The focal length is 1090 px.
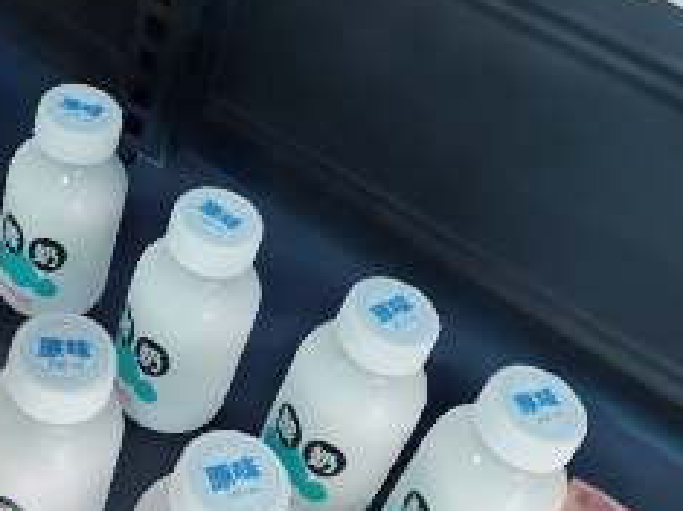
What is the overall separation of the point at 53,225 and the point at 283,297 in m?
0.163

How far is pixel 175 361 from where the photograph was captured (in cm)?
48.9

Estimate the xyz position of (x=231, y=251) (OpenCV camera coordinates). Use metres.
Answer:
(-0.046, -0.002, 0.456)

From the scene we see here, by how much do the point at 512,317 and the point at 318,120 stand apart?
0.156m

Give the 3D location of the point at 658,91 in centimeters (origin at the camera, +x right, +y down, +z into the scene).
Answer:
(14.4, -7.7, 53.4)

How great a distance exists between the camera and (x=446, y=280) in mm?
657

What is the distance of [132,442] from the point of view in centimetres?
52.6

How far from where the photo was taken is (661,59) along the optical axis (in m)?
0.525

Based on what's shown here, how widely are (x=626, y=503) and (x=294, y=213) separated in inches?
9.52

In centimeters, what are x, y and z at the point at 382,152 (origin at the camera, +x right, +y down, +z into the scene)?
(2.2, -5.9, 62.8)

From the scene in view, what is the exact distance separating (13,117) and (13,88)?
2.9 cm

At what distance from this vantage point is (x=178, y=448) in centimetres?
53.2

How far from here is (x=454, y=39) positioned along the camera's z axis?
0.567 metres

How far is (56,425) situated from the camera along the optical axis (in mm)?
398

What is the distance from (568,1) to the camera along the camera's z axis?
529 millimetres

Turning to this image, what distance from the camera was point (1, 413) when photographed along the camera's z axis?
0.401 meters
